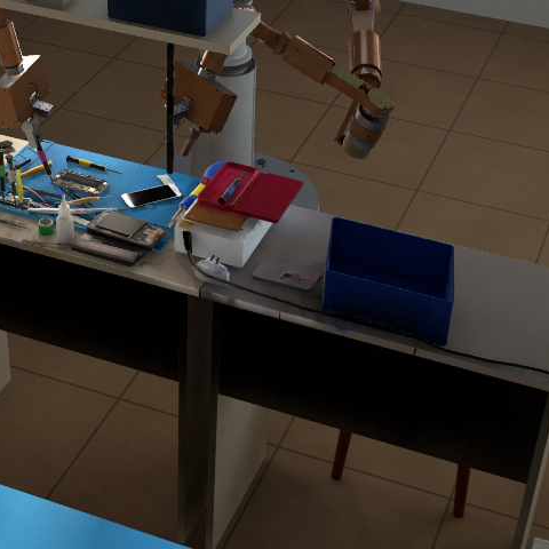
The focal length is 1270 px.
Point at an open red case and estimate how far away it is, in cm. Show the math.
Pixel: (273, 203)
Endpoints: (201, 179), (291, 202)
Apparent span = sqrt((291 - 201)^2 + (202 - 179)^2) = 93 px
Real span: about 20.3 cm
Depth = focal length * real span / apparent span = 1270 * 20.3 / 93 = 277.2 cm
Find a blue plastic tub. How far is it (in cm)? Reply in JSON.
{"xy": [399, 279], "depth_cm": 255.6}
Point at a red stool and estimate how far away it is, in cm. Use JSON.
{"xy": [462, 479], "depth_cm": 299.4}
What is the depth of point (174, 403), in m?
3.369
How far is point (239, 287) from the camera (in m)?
2.479
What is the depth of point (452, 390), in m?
2.414
